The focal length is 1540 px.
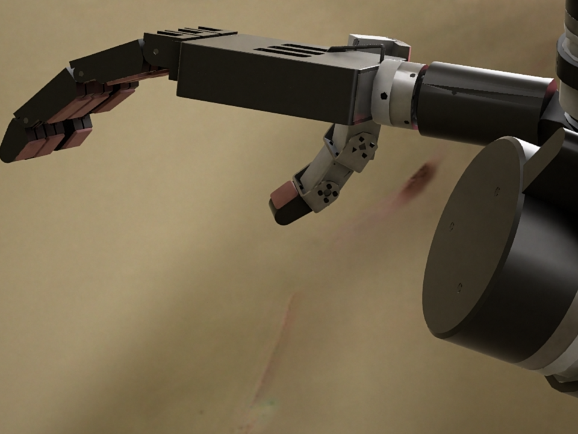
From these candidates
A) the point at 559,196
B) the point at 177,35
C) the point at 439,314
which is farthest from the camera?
the point at 177,35

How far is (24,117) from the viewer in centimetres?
111.0

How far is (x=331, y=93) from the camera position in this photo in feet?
3.33

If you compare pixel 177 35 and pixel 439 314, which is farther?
pixel 177 35

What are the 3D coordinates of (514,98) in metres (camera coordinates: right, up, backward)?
(0.146, 0.077, -1.003)

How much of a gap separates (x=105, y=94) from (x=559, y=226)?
0.55m

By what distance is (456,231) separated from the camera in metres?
0.72

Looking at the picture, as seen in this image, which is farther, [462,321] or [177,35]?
[177,35]

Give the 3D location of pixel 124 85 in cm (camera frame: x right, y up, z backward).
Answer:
(-12.4, 9.9, -116.3)

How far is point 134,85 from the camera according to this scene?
1.18 m

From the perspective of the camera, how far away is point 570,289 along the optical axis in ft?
2.18

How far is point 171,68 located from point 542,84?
253 millimetres

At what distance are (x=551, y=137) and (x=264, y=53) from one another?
41.5 centimetres

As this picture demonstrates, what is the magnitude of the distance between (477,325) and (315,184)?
0.50 m

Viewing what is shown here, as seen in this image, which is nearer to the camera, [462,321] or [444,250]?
[462,321]

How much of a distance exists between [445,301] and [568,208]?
2.96 inches

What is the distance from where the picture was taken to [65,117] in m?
1.12

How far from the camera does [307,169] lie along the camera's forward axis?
118.2 cm

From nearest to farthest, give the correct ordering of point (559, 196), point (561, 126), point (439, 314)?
1. point (559, 196)
2. point (439, 314)
3. point (561, 126)

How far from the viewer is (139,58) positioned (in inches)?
42.18

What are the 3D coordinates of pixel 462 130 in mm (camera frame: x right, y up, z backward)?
(114, 57, -1020)

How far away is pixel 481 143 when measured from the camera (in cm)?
102.4

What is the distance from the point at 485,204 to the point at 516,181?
0.096ft
